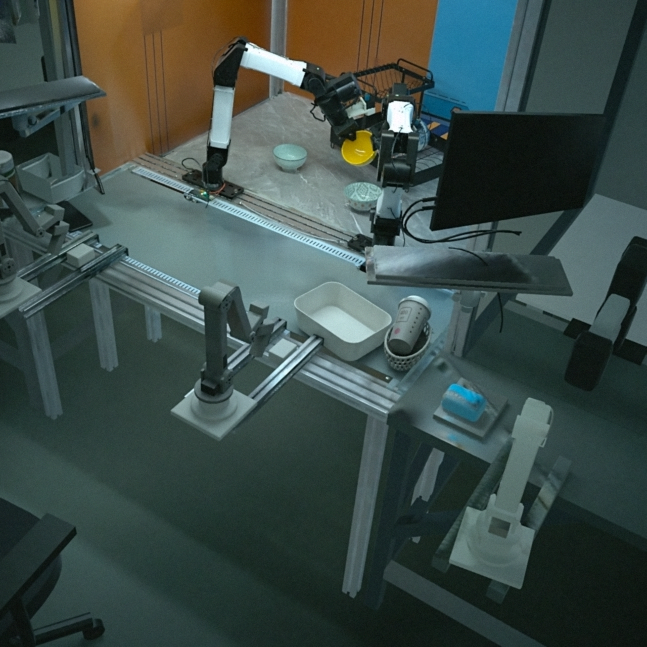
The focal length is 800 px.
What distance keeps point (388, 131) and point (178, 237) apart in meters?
0.70

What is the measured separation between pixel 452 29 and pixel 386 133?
956 millimetres

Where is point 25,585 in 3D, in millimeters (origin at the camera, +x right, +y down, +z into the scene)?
(-549, 482, 1469)

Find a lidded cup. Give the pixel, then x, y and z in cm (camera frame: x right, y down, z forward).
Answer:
(411, 315), at (20.6, -1.8, 187.8)

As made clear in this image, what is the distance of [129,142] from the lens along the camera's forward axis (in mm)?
2577

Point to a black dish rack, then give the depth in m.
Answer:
[388, 66], 2.758 m

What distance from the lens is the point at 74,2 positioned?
7.106 feet

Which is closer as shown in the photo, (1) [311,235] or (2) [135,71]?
(1) [311,235]

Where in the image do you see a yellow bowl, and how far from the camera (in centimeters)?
(354, 152), 247.7 centimeters

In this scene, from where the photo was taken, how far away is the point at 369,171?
2659 millimetres

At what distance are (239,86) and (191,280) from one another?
1147 mm

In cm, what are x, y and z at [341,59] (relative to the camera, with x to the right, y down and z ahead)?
(6.8, -97.4, 295.4)

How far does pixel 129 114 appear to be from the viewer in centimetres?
252.9

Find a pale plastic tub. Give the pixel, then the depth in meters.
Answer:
(352, 316), 2.038 meters

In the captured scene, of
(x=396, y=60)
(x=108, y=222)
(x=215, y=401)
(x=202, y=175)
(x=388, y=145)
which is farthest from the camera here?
(x=396, y=60)

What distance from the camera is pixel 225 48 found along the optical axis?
2.80 m

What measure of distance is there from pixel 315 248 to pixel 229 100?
49.6cm

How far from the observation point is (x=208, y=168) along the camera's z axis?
2.43m

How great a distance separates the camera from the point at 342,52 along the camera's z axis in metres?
2.94

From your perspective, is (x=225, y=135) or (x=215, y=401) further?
(x=225, y=135)

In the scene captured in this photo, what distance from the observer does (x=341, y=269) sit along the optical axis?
220.9cm

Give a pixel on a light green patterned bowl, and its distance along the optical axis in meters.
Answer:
[357,196], 2.482 meters
